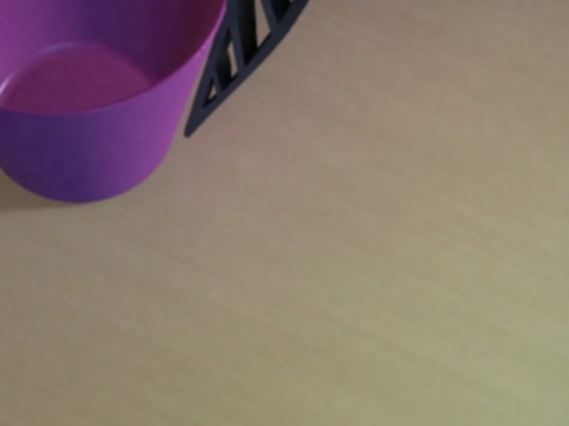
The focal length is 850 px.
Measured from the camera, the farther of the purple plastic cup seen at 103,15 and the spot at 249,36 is the purple plastic cup seen at 103,15.
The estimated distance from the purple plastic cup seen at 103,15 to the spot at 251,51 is 7.4 cm.
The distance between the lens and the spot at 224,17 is 19.0 cm.
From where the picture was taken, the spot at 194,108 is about 20.8 cm away.
